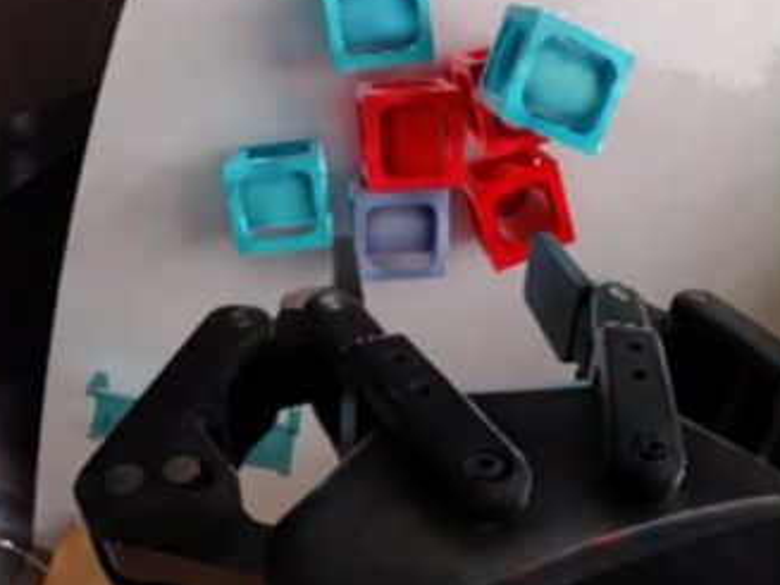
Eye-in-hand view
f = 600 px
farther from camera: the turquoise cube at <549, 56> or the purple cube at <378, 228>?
purple cube

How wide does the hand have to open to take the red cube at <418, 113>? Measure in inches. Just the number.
1.8

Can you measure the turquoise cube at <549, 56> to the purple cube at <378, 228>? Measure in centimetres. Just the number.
11.6

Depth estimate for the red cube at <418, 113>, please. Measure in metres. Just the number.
0.262

